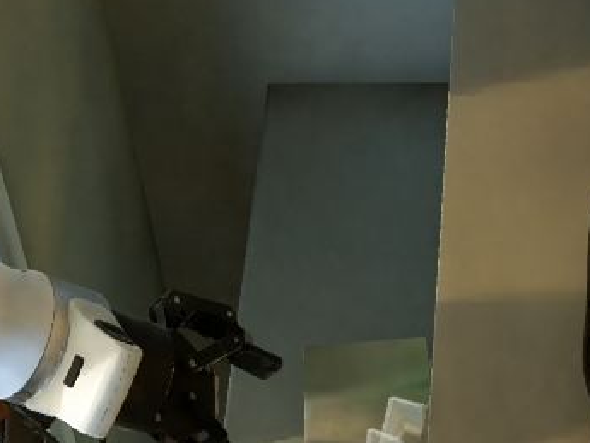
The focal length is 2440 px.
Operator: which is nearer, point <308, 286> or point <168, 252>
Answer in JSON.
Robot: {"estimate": "point <308, 286>"}
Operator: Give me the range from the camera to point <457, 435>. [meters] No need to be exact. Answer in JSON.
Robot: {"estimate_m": 1.6}
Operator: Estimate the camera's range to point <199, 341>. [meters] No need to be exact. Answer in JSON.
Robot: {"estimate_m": 2.7}
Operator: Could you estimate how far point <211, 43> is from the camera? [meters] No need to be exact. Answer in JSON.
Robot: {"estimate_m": 2.3}
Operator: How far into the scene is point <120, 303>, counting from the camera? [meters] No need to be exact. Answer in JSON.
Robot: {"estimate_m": 2.4}
